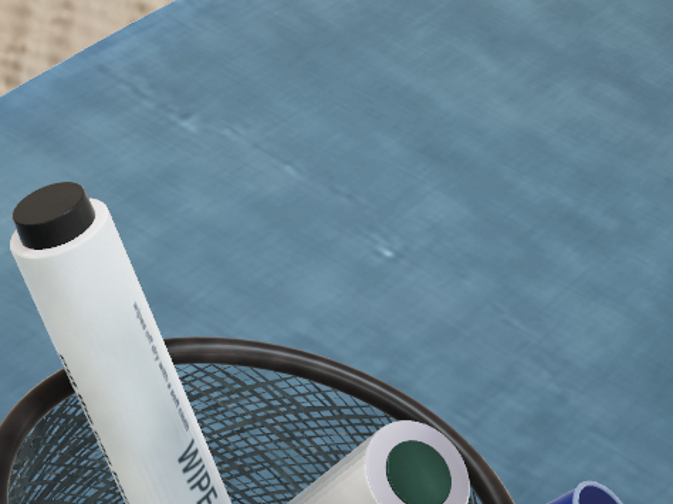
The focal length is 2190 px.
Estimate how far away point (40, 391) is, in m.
0.357
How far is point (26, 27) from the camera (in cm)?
117.1
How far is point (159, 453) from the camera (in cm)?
35.4
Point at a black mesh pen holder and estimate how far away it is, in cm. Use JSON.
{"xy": [273, 355], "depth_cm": 37.7}
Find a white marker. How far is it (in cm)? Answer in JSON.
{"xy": [152, 473], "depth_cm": 35.6}
